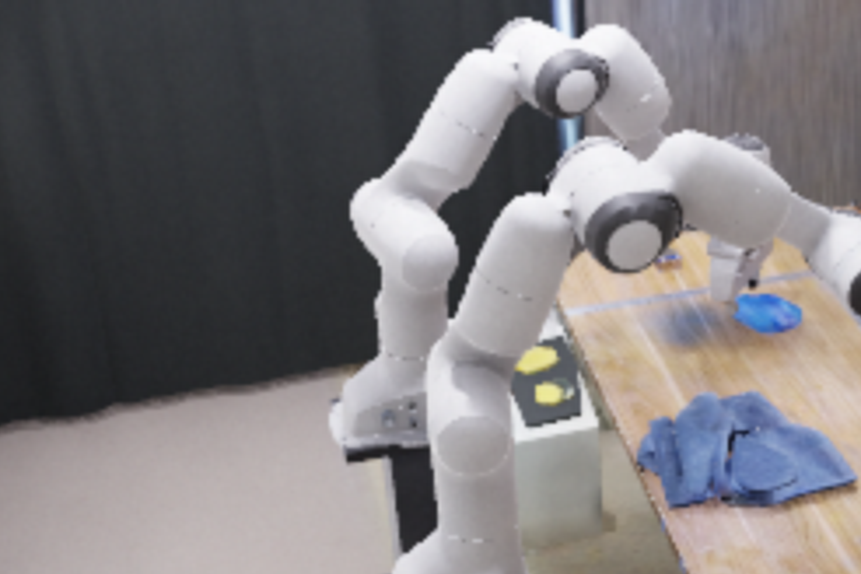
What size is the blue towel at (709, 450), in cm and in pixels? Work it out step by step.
Physical size: about 29.8 cm
Endpoints: (637, 453), (836, 446)
Size in pixels = sqrt((836 - 637)^2 + (453 - 446)^2) = 199 px
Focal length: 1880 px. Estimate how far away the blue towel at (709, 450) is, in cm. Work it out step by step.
Depth = focal length * physical size / size in pixels = 1880 * 29.8 / 199 = 281.5 cm
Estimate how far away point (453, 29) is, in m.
4.379
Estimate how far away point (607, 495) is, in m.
4.333
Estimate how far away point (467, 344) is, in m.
2.441
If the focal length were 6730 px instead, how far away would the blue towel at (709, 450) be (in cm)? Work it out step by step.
Depth = focal length * physical size / size in pixels = 6730 * 29.8 / 199 = 1007.8 cm
